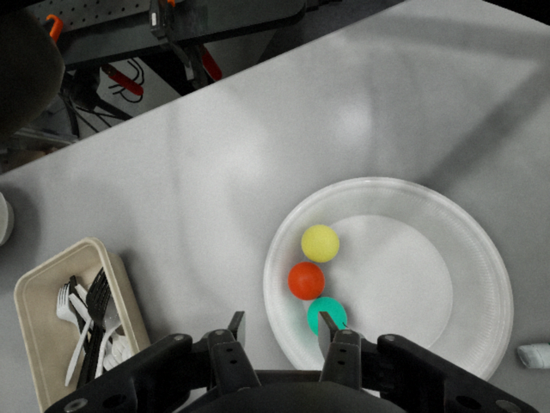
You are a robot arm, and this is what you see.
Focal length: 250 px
Input: How far back from the lens is the yellow ball near 314,243 (mm)?
Output: 243
Input: From where the camera sits, does the white plastic utensil near 75,358 lie nearer than the orange red ball near 304,281? Write 1 for yes and 0 for no.
Output: 0
Input: Estimate the distance from the camera to the black plastic fork near 96,298. (Unit: mm)
Output: 305
Input: distance camera the point at 345,185
(Unit: mm)
Output: 257
